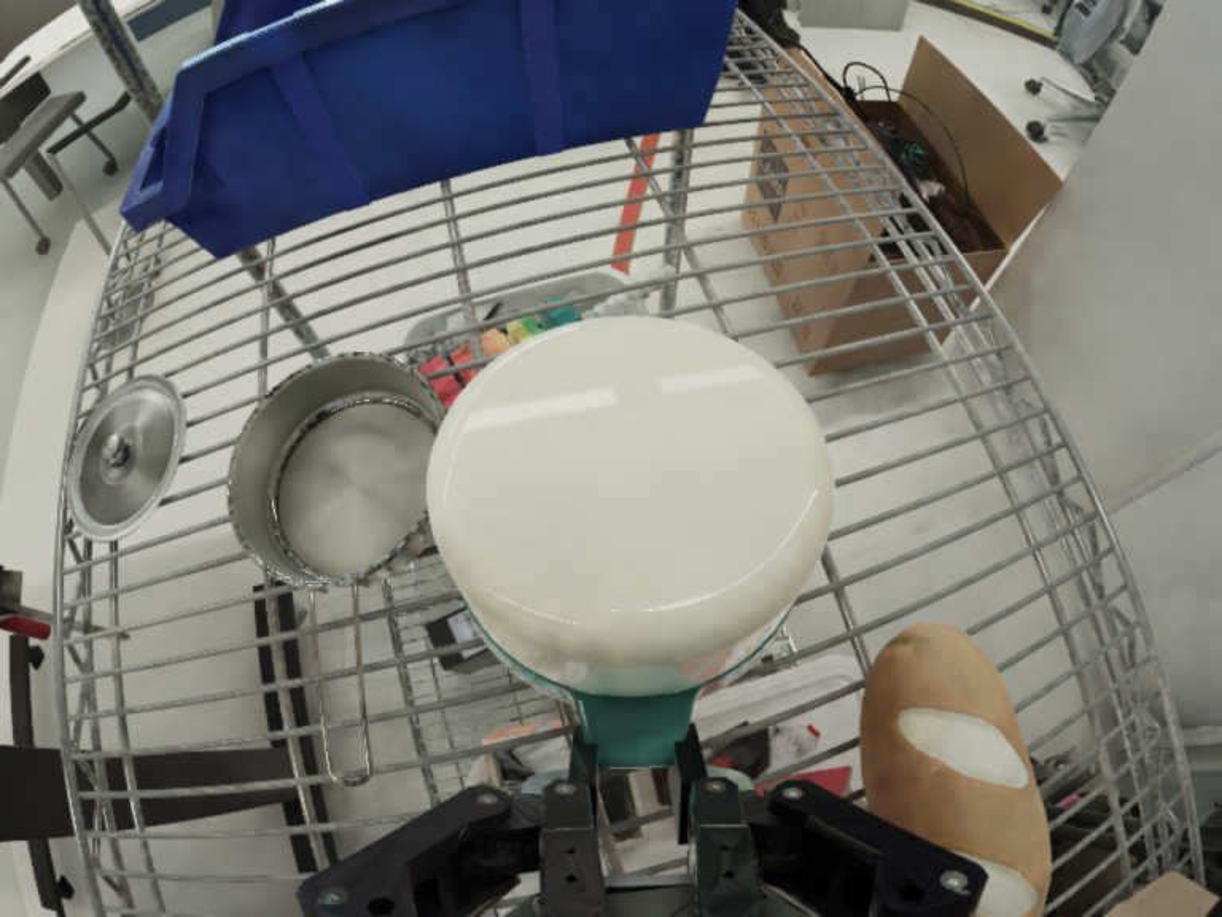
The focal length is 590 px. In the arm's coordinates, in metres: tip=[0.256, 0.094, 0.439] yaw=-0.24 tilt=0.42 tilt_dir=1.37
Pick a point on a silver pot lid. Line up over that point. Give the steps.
Silver pot lid: pixel (132, 462)
Spot straight below the gripper: (624, 718)
Error right in the image ~ -0.258 m
Error up in the image ~ 0.110 m
Image right, in the arm's axes = (cos(yaw), sin(yaw)) = (cos(-0.24), sin(-0.24)) = (0.971, -0.238)
Image up, in the arm's axes = (-sin(yaw), cos(yaw)) = (0.238, 0.971)
Move = error right * image right + error up * image up = -0.258 * (0.971, -0.238) + 0.110 * (0.238, 0.971) = (-0.224, 0.168) m
Goal = tip + move = (0.256, 0.094) + (-0.224, 0.168) = (0.032, 0.262) m
Length of the move = sqrt((-0.224)**2 + 0.168**2) = 0.280 m
Lined up before moving (within 0.02 m)? 0.280 >= 0.02, so no
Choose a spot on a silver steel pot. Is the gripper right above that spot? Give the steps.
Silver steel pot: pixel (301, 448)
Spot straight below the gripper: (624, 718)
Error right in the image ~ -0.148 m
Error up in the image ~ 0.117 m
Image right, in the arm's axes = (cos(yaw), sin(yaw)) = (cos(-0.24), sin(-0.24)) = (0.971, -0.238)
Image up, in the arm's axes = (-sin(yaw), cos(yaw)) = (0.238, 0.971)
Move = error right * image right + error up * image up = -0.148 * (0.971, -0.238) + 0.117 * (0.238, 0.971) = (-0.116, 0.149) m
Goal = tip + move = (0.256, 0.094) + (-0.116, 0.149) = (0.140, 0.243) m
Length of the move = sqrt((-0.116)**2 + 0.149**2) = 0.189 m
Lined up (within 0.02 m)? 0.189 >= 0.02, so no
